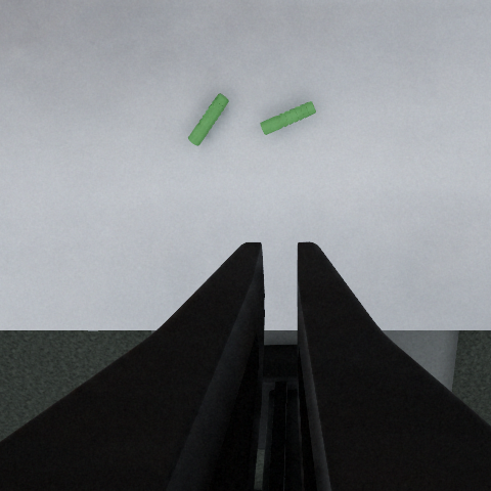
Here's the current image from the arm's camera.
If I wanted my jaws lined up with the green wall plug located at (206, 119), how far would I slide sideways? Say it as you would aloud.
Left by thirty-seven millimetres.
What forward distance along the approach axis separates the fingertips from the green wall plug located at (206, 119)? Say it as you would aloud.
One hundred forty-two millimetres.
which way to nudge the arm for the spot at (108, 99), left or right
Left.
What's the sideways correction so the jaws line up with the spot at (449, 29)? Say it as you would aloud.
Right by sixty-six millimetres.
In this wrist-cam shot, is the spot at (68, 51) on the left or the right side of the fingers?
Left.
